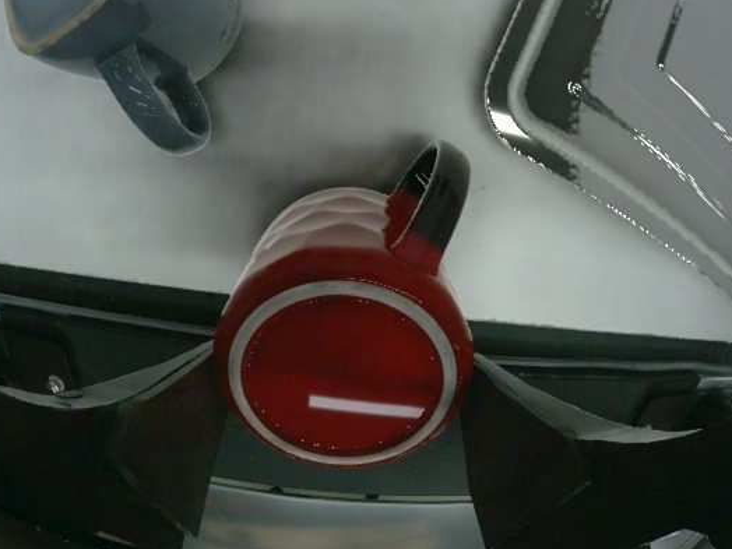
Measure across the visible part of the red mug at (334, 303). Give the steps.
Actual span ≈ 6.6 cm
Endpoints: (226, 305), (459, 302)
Apparent span = √((459 − 226)² + (305 − 302)²) = 233 px
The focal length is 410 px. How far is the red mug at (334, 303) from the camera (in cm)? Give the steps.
Distance from the camera = focal length × actual span / apparent span = 410 × 6.6 / 233 = 11.6 cm
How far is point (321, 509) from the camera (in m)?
0.286
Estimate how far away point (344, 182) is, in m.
0.183
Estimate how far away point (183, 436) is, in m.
0.096
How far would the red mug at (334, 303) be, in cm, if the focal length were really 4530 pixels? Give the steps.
Distance from the camera = focal length × actual span / apparent span = 4530 × 6.6 / 233 = 128.3 cm
